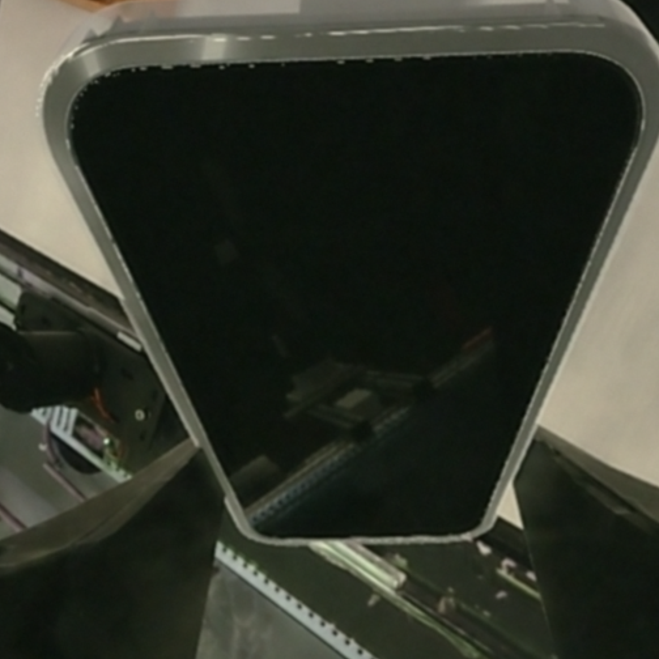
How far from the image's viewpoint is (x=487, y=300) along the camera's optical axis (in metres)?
0.091

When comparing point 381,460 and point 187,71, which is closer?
point 187,71

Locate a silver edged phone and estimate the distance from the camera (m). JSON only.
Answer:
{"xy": [311, 238], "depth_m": 0.082}

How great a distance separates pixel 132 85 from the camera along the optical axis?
66 mm

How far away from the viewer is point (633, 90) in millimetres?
65

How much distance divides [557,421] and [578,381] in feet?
0.087

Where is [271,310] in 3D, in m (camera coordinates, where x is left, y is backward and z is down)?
(0.009, -0.093, -0.003)

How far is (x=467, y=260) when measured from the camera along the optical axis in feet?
0.277

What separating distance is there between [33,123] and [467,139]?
0.601 m

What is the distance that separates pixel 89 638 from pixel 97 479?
48.4cm

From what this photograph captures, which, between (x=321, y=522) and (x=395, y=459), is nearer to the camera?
(x=395, y=459)

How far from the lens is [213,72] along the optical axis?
6.5 cm

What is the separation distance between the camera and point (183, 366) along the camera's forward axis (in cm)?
10.6

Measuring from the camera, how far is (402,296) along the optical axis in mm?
90

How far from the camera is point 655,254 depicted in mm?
301

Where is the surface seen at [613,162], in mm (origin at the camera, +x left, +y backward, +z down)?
(-36, -71, -21)

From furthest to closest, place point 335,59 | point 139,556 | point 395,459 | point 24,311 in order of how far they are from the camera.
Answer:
1. point 24,311
2. point 395,459
3. point 139,556
4. point 335,59
